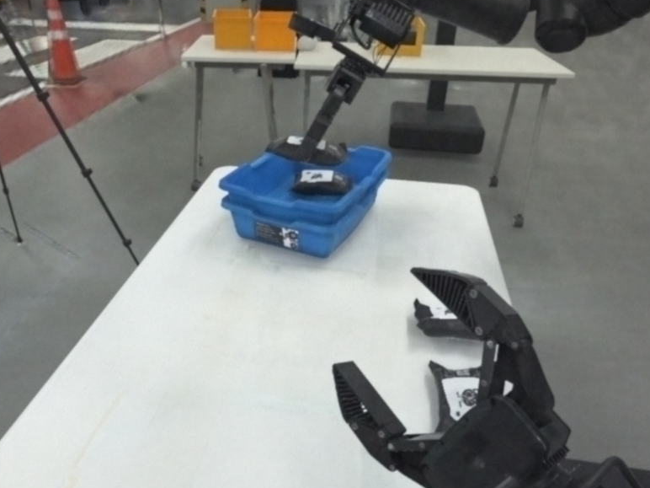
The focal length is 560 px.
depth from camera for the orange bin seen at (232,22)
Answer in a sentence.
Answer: Looking through the camera, the orange bin seen at (232,22) is about 267 centimeters away.
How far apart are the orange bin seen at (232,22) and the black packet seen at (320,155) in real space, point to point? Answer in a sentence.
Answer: Taking depth into account, the orange bin seen at (232,22) and the black packet seen at (320,155) are 201 centimeters apart.
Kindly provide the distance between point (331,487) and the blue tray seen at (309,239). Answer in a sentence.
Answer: In the real scene, point (331,487) and the blue tray seen at (309,239) are separated by 47 centimeters, point to point.
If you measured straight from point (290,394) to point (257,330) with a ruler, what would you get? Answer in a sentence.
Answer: Going straight from point (290,394) to point (257,330) covers 14 centimeters.
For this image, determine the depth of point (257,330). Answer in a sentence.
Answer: The distance from the camera to point (257,330) is 81 centimeters.
